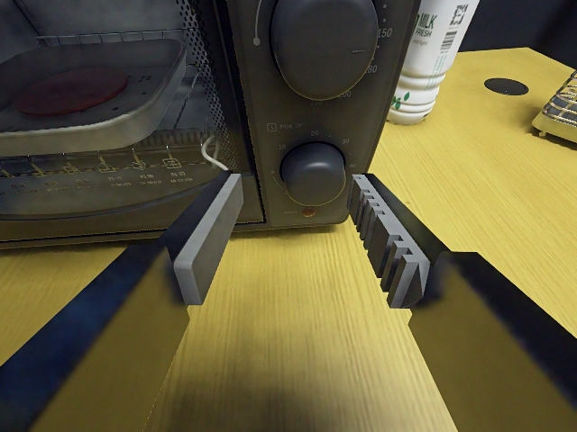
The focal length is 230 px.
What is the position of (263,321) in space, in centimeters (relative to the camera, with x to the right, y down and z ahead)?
(-1.7, 7.4, 16.1)

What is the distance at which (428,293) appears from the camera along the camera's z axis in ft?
0.128

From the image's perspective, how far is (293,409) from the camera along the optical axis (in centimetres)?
13.1

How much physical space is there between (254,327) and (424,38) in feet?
1.015

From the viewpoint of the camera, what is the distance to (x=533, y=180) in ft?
0.766

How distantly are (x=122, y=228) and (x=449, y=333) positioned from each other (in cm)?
20.1

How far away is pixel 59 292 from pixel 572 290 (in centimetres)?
38.4

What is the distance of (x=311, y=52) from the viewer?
7.3cm

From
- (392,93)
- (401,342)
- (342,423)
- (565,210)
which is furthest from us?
(565,210)

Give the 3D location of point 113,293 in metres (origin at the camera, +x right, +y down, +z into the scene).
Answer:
(-0.021, 0.009, 0.028)

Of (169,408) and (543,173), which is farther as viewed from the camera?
(543,173)

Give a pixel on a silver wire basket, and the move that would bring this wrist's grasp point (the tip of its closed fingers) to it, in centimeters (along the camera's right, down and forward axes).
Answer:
(559, 124), offset (29.9, -9.3, 17.7)

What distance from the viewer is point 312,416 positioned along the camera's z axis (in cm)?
12.9

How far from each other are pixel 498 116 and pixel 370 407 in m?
0.379

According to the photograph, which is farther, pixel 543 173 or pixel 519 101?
pixel 519 101

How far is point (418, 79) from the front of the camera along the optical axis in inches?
10.15

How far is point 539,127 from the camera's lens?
27.0 cm

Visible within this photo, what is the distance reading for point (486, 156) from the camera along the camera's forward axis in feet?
0.849
